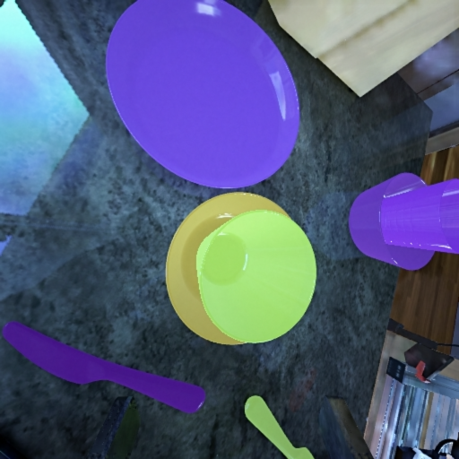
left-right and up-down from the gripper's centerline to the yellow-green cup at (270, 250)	right: 3.5 cm, then up: 3.7 cm
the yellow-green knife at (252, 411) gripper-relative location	right: 2.3 cm, then down: 13.3 cm, then forward: 4.5 cm
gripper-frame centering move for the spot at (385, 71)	right: 19.7 cm, then up: 22.0 cm
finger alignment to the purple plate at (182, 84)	left: 4.7 cm, then up: 18.3 cm
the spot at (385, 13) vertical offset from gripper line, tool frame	up: 25.2 cm
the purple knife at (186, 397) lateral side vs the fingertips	left
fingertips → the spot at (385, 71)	36.3 cm
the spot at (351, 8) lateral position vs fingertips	right: 12.7 cm
